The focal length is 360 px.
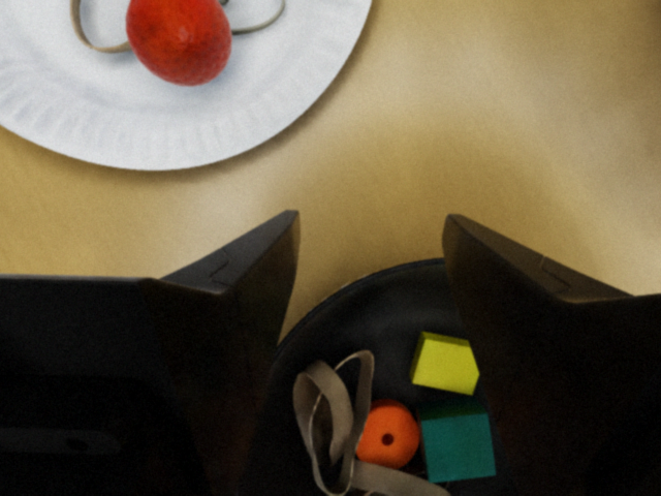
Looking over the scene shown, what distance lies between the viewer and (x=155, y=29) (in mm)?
146

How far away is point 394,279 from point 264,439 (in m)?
0.09

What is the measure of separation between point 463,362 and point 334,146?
0.13m

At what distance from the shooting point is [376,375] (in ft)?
0.66

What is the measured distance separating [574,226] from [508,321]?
0.16 metres

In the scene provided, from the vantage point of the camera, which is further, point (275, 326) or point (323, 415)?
point (323, 415)

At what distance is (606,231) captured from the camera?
0.652 ft

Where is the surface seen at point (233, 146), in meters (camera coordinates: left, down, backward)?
(0.047, -0.050, -0.180)

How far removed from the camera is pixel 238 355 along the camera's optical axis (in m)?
0.07

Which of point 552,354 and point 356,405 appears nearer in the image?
point 552,354

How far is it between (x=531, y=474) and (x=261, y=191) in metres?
0.17

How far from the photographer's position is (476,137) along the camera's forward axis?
0.20 metres

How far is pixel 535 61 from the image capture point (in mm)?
192

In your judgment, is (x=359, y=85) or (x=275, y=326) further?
(x=359, y=85)

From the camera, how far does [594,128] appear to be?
195 millimetres

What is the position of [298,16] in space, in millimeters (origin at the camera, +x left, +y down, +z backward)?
(16, -118, -186)

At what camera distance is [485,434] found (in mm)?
178
